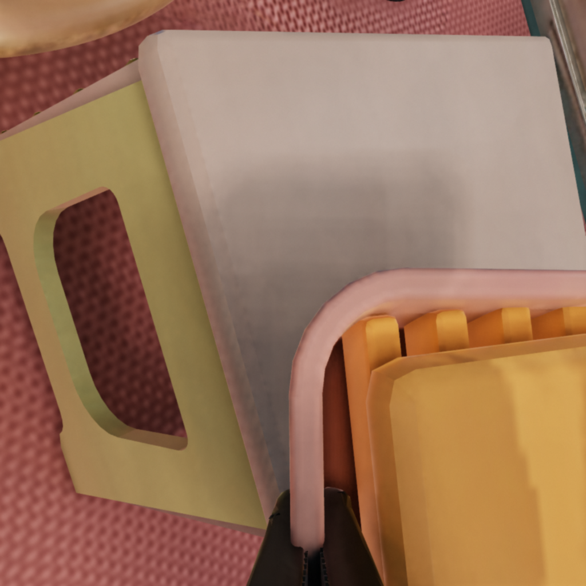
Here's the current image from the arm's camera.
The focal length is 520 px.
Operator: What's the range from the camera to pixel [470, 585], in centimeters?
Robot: 7.9 centimeters
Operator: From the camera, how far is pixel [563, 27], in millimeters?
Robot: 661 millimeters
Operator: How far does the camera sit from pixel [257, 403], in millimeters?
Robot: 144 millimeters
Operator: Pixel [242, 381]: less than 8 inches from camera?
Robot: yes
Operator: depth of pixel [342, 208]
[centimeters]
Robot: 16.5 centimeters
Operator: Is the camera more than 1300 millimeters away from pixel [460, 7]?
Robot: no
